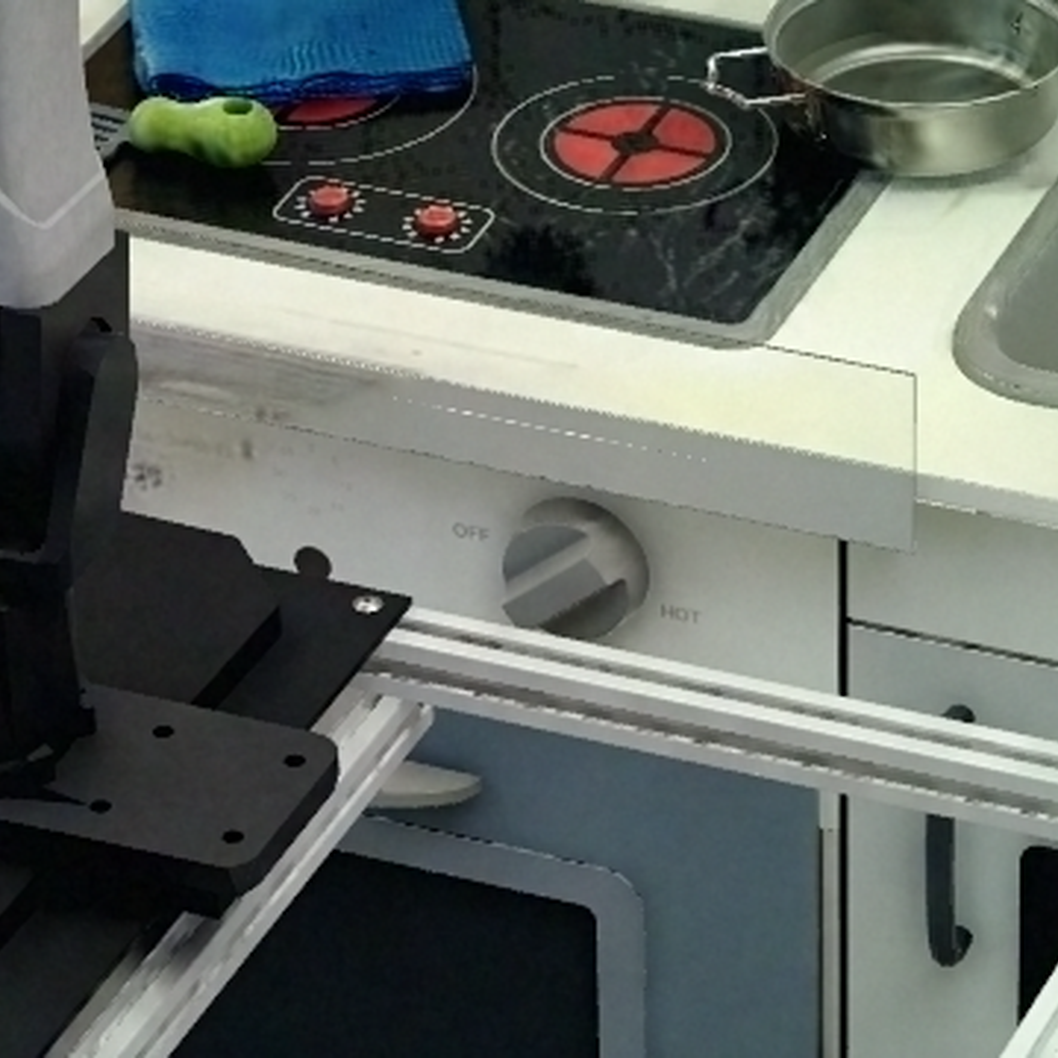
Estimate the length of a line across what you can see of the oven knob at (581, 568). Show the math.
Real size ~ 4.6 cm
Endpoints: (503, 568), (649, 568)
Size in pixels = 649 - 503 = 146 px
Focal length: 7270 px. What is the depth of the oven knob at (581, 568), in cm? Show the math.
Depth = focal length * real size / size in pixels = 7270 * 4.6 / 146 = 229.1 cm
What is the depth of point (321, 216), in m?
2.296
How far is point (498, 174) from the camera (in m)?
2.313
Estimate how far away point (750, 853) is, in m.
2.262
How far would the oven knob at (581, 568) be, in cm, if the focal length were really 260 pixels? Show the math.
Depth = focal length * real size / size in pixels = 260 * 4.6 / 146 = 8.2 cm
